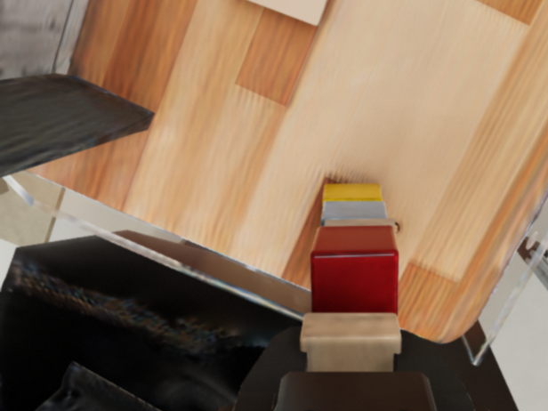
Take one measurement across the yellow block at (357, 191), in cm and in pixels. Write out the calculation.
Physical size: about 2.8 cm
Endpoints: (322, 193), (380, 191)
Apparent size = sqrt((380 - 322)^2 + (193 - 191)^2) = 58 px
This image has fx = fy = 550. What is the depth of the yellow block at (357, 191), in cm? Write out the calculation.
Depth = focal length * physical size / apparent size = 550 * 2.8 / 58 = 26.6 cm
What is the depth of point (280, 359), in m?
0.153
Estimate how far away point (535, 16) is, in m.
0.263
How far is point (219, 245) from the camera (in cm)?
29.6
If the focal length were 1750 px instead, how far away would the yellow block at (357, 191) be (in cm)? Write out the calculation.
Depth = focal length * physical size / apparent size = 1750 * 2.8 / 58 = 84.5 cm
